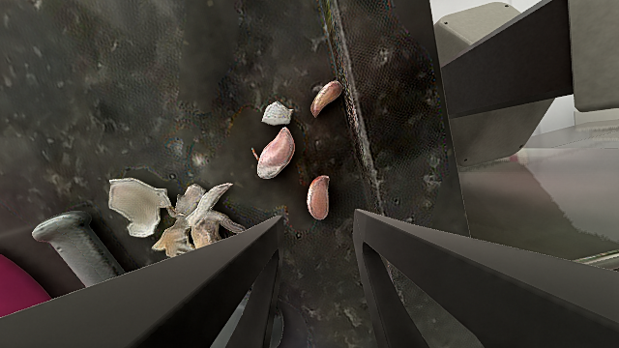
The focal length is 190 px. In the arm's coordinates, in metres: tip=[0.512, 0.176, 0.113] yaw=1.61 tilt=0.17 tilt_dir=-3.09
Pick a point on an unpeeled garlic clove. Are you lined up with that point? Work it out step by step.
Unpeeled garlic clove: at (319, 188)
Where the gripper would land: (315, 203)
Offset right in the image ≈ 0.002 m
Offset up in the image ≈ 0.009 m
Image right, in the arm's axes = (cos(yaw), sin(yaw)) = (cos(1.61), sin(1.61)) = (-0.039, 0.999)
Image up, in the arm's axes = (-sin(yaw), cos(yaw)) = (-0.999, -0.039)
Move = offset right × image right + offset up × image up = 0.002 × (-0.039, 0.999) + 0.009 × (-0.999, -0.039) = (-0.009, 0.002) m
Target = tip + move = (0.512, 0.176) + (-0.009, 0.002) = (0.503, 0.178) m
Distance to move = √((-0.009)² + 0.002²) = 0.009 m
Lined up (within 0.02 m)? 0.009 < 0.02, so yes
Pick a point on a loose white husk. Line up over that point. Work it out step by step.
Loose white husk: at (278, 113)
Where the gripper would land: (315, 203)
Offset right in the image ≈ -0.024 m
Offset up in the image ≈ 0.055 m
Image right, in the arm's axes = (cos(yaw), sin(yaw)) = (cos(1.61), sin(1.61)) = (-0.039, 0.999)
Image up, in the arm's axes = (-sin(yaw), cos(yaw)) = (-0.999, -0.039)
Move = offset right × image right + offset up × image up = -0.024 × (-0.039, 0.999) + 0.055 × (-0.999, -0.039) = (-0.054, -0.026) m
Target = tip + move = (0.512, 0.176) + (-0.054, -0.026) = (0.458, 0.150) m
Distance to move = √((-0.054)² + (-0.026)²) = 0.060 m
Lined up already (within 0.02 m)? 0.060 ≥ 0.02, so no
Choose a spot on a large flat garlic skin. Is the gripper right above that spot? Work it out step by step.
Large flat garlic skin: at (132, 196)
Where the gripper would land: (315, 203)
Offset right in the image ≈ -0.123 m
Offset up in the image ≈ 0.001 m
Image right, in the arm's axes = (cos(yaw), sin(yaw)) = (cos(1.61), sin(1.61)) = (-0.039, 0.999)
Image up, in the arm's axes = (-sin(yaw), cos(yaw)) = (-0.999, -0.039)
Move = offset right × image right + offset up × image up = -0.123 × (-0.039, 0.999) + 0.001 × (-0.999, -0.039) = (0.004, -0.123) m
Target = tip + move = (0.512, 0.176) + (0.004, -0.123) = (0.516, 0.053) m
Distance to move = √(0.004² + (-0.123)²) = 0.123 m
Lined up (within 0.02 m)? 0.123 ≥ 0.02, so no
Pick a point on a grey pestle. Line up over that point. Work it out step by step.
Grey pestle: at (75, 226)
Where the gripper would land: (315, 203)
Offset right in the image ≈ -0.151 m
Offset up in the image ≈ -0.016 m
Image right, in the arm's axes = (cos(yaw), sin(yaw)) = (cos(1.61), sin(1.61)) = (-0.039, 0.999)
Image up, in the arm's axes = (-sin(yaw), cos(yaw)) = (-0.999, -0.039)
Move = offset right × image right + offset up × image up = -0.151 × (-0.039, 0.999) + (-0.016) × (-0.999, -0.039) = (0.022, -0.150) m
Target = tip + move = (0.512, 0.176) + (0.022, -0.150) = (0.534, 0.026) m
Distance to move = √(0.022² + (-0.150)²) = 0.152 m
Lined up already (within 0.02 m)? 0.152 ≥ 0.02, so no
